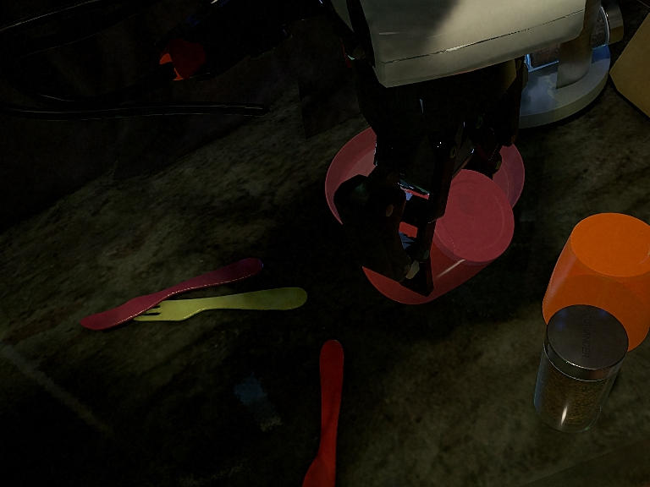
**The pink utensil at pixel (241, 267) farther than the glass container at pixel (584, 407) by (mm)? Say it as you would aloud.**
one hundred seventy-seven millimetres

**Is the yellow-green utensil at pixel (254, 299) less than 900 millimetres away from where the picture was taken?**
yes

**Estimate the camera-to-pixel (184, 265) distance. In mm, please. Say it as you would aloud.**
five hundred forty-six millimetres

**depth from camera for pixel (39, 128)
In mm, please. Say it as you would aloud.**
six hundred twenty-nine millimetres

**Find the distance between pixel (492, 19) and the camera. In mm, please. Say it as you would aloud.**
one hundred sixty millimetres

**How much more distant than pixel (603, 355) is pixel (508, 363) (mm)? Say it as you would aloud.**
one hundred five millimetres

